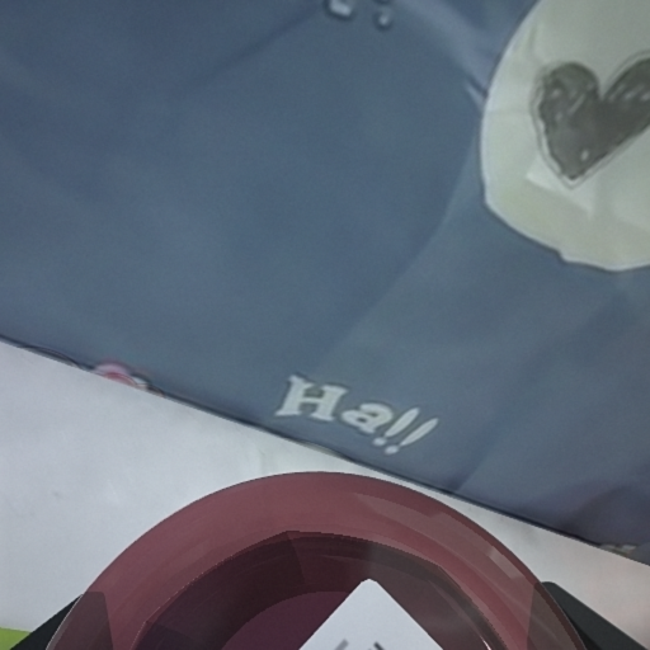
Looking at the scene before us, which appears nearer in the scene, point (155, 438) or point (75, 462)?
point (75, 462)

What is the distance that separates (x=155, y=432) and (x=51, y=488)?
2.56 inches

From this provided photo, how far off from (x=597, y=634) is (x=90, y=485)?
0.851 feet

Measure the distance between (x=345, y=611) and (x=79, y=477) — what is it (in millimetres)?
267

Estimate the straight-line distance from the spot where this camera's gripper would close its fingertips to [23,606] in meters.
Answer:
0.19

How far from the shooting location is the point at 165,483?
1.060 feet

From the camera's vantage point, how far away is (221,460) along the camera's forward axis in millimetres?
354

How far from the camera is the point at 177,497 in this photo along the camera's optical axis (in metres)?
0.32

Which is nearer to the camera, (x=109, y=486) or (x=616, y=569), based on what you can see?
(x=109, y=486)

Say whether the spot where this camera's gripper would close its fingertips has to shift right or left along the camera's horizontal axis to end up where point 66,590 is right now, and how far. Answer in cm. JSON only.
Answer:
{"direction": "left", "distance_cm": 10.1}

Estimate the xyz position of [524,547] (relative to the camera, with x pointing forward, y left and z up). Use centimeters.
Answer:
(45.4, -13.8, -15.4)

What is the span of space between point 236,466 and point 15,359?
125 mm

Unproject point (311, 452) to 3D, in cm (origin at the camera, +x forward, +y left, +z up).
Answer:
(39.9, 0.8, -7.7)

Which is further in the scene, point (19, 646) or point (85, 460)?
point (85, 460)

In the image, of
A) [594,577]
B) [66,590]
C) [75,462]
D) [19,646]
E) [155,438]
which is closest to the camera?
[19,646]

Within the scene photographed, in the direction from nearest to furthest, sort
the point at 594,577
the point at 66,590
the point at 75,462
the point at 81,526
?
the point at 66,590, the point at 81,526, the point at 75,462, the point at 594,577

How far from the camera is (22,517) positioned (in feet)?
0.89

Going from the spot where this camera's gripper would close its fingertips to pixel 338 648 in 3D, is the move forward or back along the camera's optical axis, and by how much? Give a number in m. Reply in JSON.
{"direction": "back", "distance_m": 0.046}

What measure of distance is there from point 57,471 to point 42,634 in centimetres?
22.5

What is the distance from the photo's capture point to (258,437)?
1.255 feet

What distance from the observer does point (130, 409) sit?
0.34 m

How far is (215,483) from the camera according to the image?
0.34m

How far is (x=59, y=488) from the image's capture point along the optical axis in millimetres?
289

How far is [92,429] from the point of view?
1.053ft

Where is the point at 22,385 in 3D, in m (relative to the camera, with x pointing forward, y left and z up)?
(0.316, 0.146, -0.029)

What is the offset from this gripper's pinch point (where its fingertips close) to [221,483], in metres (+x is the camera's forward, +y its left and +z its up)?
(0.238, 0.053, -0.036)
